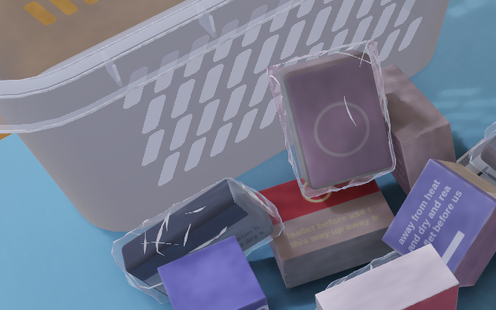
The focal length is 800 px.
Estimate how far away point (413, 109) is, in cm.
36.6
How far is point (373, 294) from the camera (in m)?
0.280
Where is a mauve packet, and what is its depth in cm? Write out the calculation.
Pixel: (346, 93)
Edge pixels: (319, 52), (353, 185)
Span in pixels = √((353 - 319)² + (185 - 52)²) = 137 px
Physical span ≈ 6.1 cm
Distance = focal length · physical span / span in pixels = 800 · 6.1 / 137 = 35.6 cm
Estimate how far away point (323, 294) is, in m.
0.283
